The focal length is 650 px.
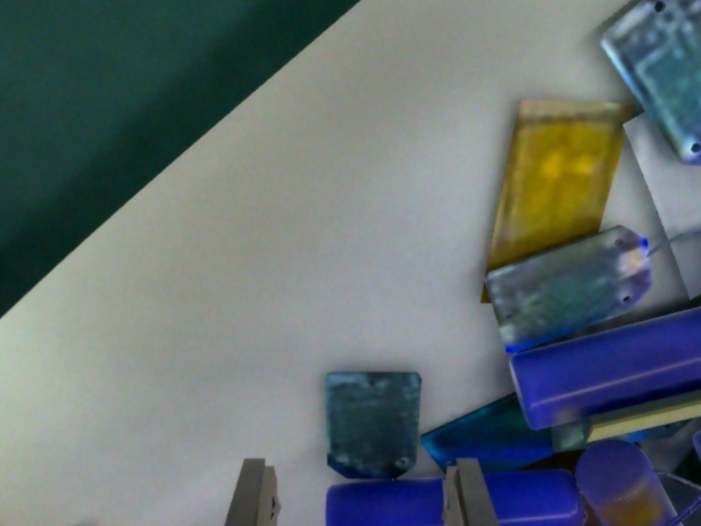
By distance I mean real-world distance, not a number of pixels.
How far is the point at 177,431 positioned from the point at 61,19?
0.863 m

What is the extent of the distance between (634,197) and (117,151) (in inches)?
36.58

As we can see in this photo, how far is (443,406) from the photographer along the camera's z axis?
172 mm

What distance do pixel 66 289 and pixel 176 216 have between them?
3.5 centimetres

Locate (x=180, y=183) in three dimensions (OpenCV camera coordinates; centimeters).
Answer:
(-3.7, -1.7, 14.3)

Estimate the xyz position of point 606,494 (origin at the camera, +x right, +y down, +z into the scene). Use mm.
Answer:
(62, 56, 157)

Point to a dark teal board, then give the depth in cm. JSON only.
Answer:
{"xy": [359, 426], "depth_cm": 17.2}

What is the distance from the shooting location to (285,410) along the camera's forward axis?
17.4cm

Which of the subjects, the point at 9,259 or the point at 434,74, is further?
the point at 9,259

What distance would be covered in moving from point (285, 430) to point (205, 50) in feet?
2.669

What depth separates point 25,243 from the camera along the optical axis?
3.410 ft

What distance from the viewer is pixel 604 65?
0.426ft

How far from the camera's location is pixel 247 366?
167 millimetres

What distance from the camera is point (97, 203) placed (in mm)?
1005

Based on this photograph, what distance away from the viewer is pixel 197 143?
13.8cm

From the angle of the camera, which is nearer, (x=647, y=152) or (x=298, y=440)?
(x=647, y=152)

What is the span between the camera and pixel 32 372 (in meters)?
0.168
